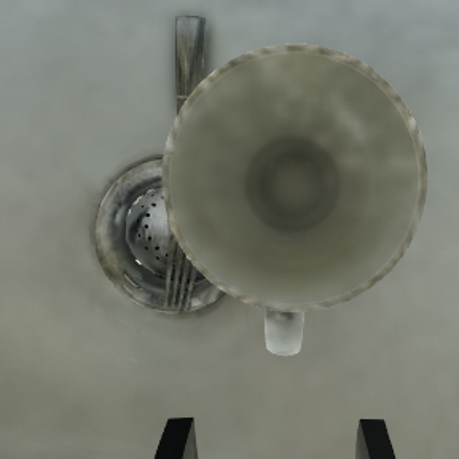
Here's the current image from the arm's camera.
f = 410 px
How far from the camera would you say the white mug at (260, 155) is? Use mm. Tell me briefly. About 277mm from the camera.
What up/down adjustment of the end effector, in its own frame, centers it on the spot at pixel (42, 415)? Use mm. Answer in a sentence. The up/down move of the end effector in its own frame that lines it up with the spot at pixel (42, 415) is 138mm down.
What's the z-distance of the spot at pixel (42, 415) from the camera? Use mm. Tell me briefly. 296mm or so.
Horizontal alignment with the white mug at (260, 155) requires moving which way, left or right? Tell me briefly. Left.
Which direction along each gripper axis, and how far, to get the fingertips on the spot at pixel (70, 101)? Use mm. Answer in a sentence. It needs 146mm to the left, 72mm up and 214mm forward.
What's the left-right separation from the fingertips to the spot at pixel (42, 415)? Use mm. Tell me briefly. Roughly 171mm to the left for the spot at pixel (42, 415).
